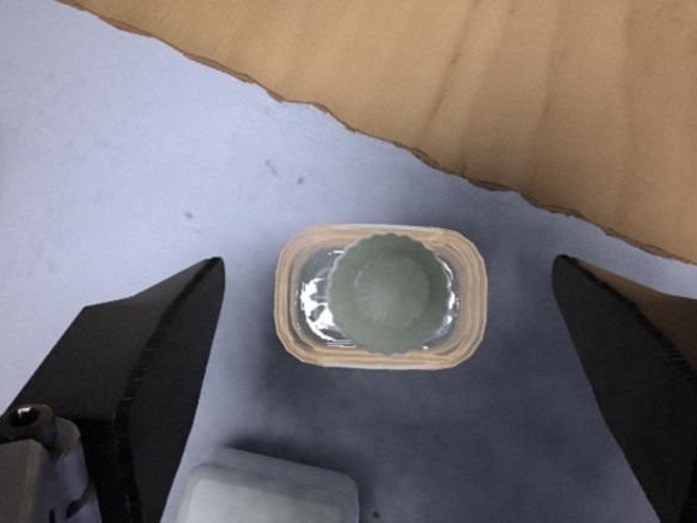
The surface at (589, 73) lies at roughly 18 centimeters from the camera.
The camera sees the surface at (281, 371) at a depth of 17 centimeters.
Relative to the camera, the surface at (79, 178) sits at a depth of 17 centimeters.
